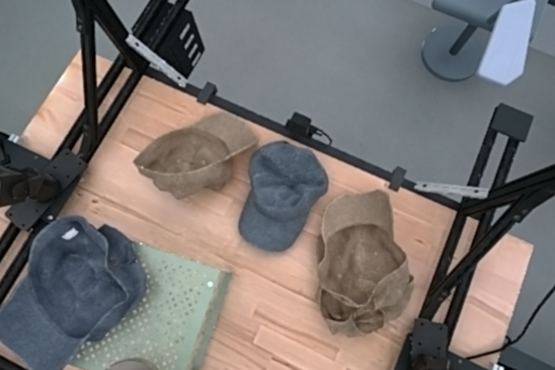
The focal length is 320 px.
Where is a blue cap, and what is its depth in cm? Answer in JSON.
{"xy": [62, 273], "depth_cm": 57.0}
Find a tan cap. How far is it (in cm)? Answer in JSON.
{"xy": [218, 131], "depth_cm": 77.4}
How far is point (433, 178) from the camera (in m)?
1.657
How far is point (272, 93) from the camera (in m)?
1.746
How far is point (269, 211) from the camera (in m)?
0.681
